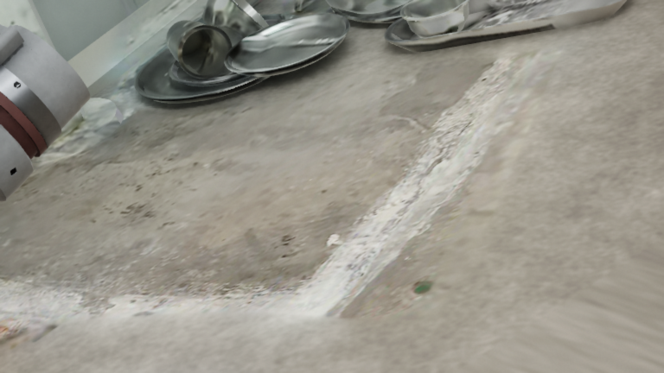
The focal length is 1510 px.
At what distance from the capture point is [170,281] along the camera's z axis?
145.5 cm

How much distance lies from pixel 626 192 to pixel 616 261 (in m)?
0.117

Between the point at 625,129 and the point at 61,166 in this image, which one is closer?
the point at 625,129

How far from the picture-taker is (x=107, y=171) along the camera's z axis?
5.727 ft

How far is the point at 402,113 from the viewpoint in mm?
1678

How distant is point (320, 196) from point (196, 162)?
215 millimetres

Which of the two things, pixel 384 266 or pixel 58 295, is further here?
pixel 58 295

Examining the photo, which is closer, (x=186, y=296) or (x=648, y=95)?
(x=186, y=296)

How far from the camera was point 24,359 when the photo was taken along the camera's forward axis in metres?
1.397

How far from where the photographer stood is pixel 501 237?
1381 mm

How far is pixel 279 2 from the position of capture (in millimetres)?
2117

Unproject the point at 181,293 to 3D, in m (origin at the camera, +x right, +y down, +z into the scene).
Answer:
(-0.142, 0.102, 1.426)

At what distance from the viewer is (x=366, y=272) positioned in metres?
1.379

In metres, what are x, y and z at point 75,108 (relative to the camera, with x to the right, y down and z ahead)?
(-0.157, -0.048, 0.924)

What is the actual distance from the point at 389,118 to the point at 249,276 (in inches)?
12.99

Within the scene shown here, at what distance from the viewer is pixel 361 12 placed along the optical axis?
77.22 inches

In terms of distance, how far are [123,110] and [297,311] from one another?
0.653 m
